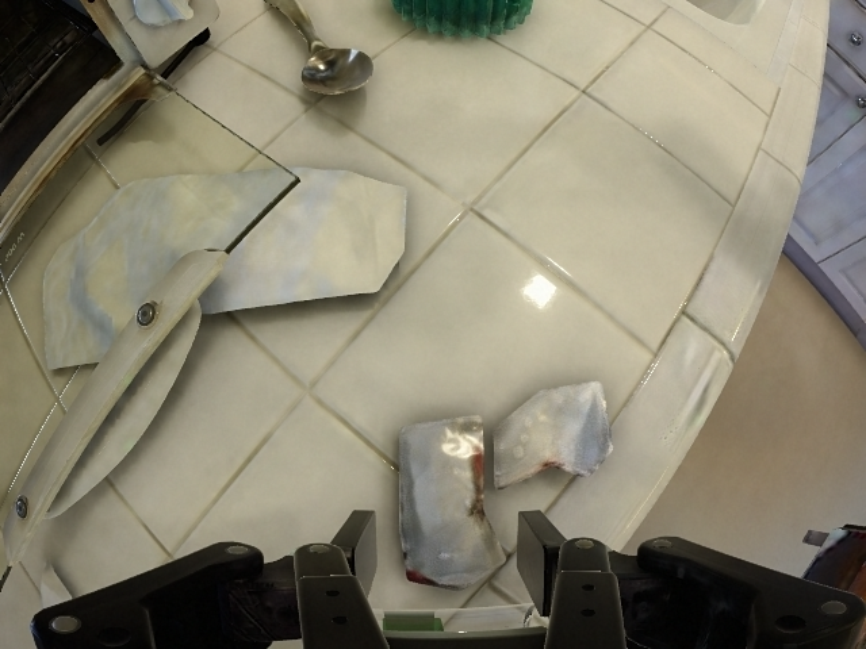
Up or down in image to aim the jaws at the metal spoon	Up.
the metal spoon L/R of the fingertips	Left.
the spot at (295, 267) above/below tool axis (wrist cam)	99 millimetres up.
horizontal and vertical end effector correction for the crumpled packet at (444, 460)	0 millimetres to the left; 22 millimetres up.
distance, fingertips to the spot at (443, 541)	23 millimetres.
jaw tips to the metal spoon forward along the approach axis	56 millimetres.
